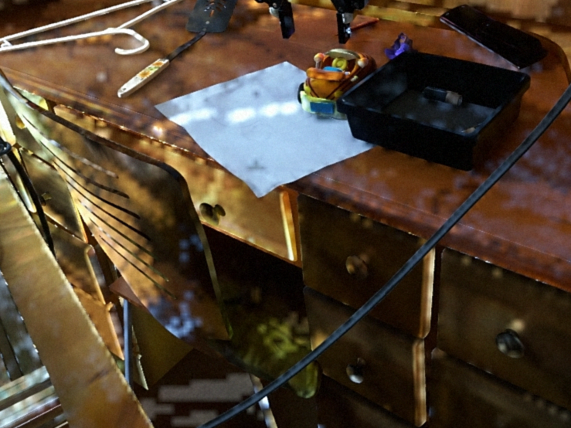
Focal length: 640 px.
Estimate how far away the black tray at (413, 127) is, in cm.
73.5
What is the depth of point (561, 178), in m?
0.662
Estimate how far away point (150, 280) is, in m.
0.950
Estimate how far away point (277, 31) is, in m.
1.084
